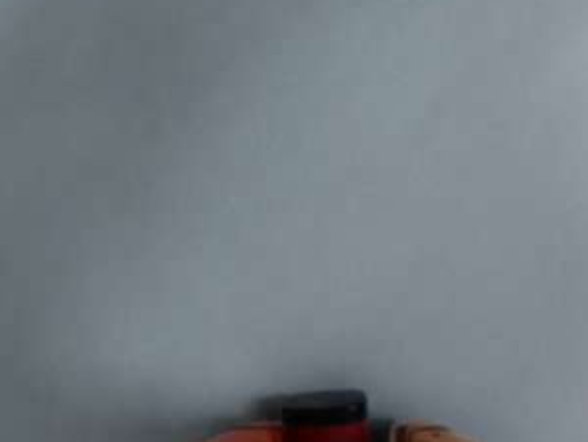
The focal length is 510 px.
Going straight from the red minifigure located at [312, 441] to point [152, 164] covers 2.5 in.
The red minifigure located at [312, 441] has a depth from the camera of 3.5 in.
The distance between the lens and point [482, 401] is 3.8 in.
The distance from the camera to point [152, 164] comes out to 4.1 in.
The image puts point [350, 73] at a depth of 3.9 in.
As the crow flies, point [243, 235] to point [152, 253] is 0.8 in.
